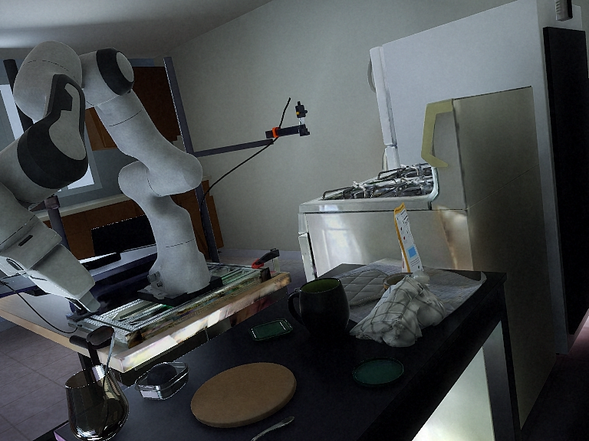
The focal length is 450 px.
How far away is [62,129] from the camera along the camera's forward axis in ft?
2.262

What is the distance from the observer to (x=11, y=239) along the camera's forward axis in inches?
25.27

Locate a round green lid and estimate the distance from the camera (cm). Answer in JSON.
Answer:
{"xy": [383, 374], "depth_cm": 77.1}

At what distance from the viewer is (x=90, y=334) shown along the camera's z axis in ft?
3.709

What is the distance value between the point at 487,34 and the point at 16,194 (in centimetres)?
181.1

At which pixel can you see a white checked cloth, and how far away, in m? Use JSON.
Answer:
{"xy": [383, 321], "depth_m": 0.868}

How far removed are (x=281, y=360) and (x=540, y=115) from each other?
4.943 feet

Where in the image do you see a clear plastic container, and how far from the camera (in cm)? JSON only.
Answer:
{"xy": [150, 393], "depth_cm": 82.9}

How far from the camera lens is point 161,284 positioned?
1298 mm

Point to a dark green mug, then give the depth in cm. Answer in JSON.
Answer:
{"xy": [325, 315], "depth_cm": 91.5}

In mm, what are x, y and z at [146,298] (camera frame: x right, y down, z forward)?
(-442, 232, 1348)

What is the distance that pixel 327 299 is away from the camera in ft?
2.998

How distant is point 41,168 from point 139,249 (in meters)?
1.024

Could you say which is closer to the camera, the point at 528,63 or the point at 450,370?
the point at 450,370

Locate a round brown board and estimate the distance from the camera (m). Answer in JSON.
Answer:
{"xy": [231, 400], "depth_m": 0.767}

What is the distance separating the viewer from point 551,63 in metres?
1.756

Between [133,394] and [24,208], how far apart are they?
413 mm

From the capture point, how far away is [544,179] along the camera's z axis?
183.9 cm

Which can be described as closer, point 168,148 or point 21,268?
point 21,268

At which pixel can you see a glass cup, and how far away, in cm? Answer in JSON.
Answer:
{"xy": [86, 402], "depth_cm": 70.5}

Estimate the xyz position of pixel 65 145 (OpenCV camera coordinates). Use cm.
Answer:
(-34.0, -11.1, 67.3)

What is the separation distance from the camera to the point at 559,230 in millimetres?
1881

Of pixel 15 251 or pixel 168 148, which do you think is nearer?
pixel 15 251
